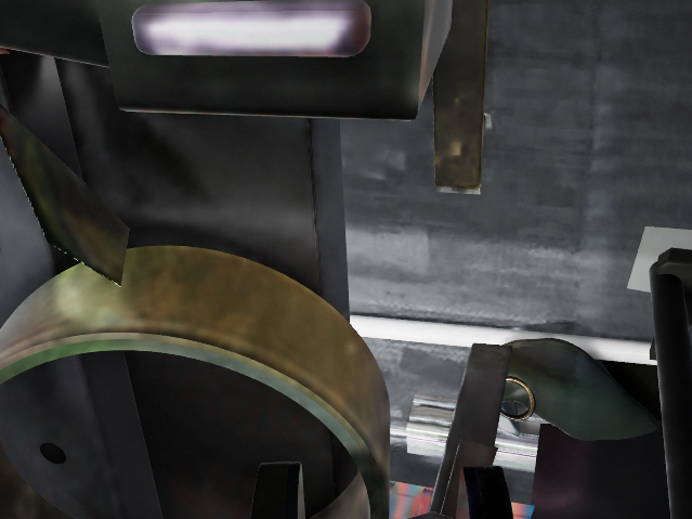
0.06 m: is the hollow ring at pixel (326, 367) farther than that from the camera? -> yep
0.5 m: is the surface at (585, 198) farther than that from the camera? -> yep
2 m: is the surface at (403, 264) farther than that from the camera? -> nope
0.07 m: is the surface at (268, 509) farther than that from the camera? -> yep
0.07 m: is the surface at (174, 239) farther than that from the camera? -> yep
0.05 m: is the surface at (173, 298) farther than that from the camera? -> yep
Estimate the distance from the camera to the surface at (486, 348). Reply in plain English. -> That's 0.396 m.
